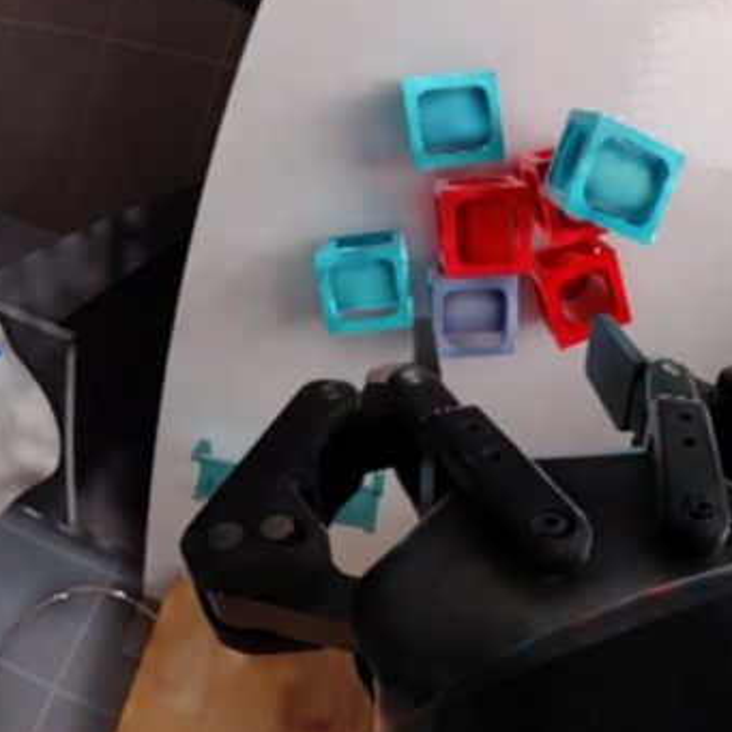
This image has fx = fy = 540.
[request] How wide is the red cube @ (490, 207), so I know how far to open the claw? Give it in mm. Leave out the unit.
[reply] 46
[request] In the actual world, the purple cube @ (454, 310) is how far from the red cube @ (490, 207)? Give it in mm. Leave out the unit.
[reply] 58
